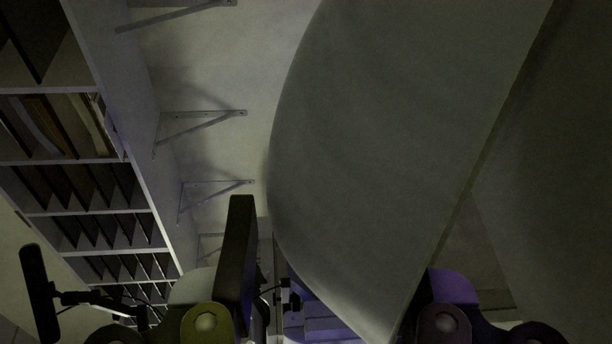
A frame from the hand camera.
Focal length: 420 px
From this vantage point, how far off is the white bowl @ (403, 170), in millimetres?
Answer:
Approx. 93 millimetres
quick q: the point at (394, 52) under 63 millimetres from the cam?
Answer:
Nope
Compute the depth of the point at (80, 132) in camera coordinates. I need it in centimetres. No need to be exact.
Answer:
Approx. 117 centimetres
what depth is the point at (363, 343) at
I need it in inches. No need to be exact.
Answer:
Approx. 43 inches
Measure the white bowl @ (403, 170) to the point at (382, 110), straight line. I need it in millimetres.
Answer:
Approx. 15 millimetres
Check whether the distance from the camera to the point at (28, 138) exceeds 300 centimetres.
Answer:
Nope
